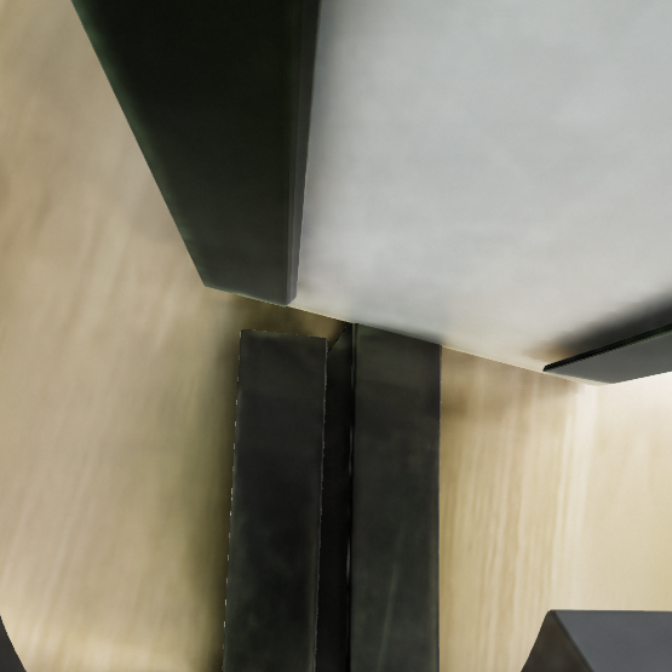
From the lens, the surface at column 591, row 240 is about 9.0 centimeters away.
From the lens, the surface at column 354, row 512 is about 15.7 centimeters away.
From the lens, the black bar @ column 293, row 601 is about 14.1 centimeters away.
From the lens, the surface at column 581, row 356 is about 13.3 centimeters away.
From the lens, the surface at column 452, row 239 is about 10.1 centimeters away.
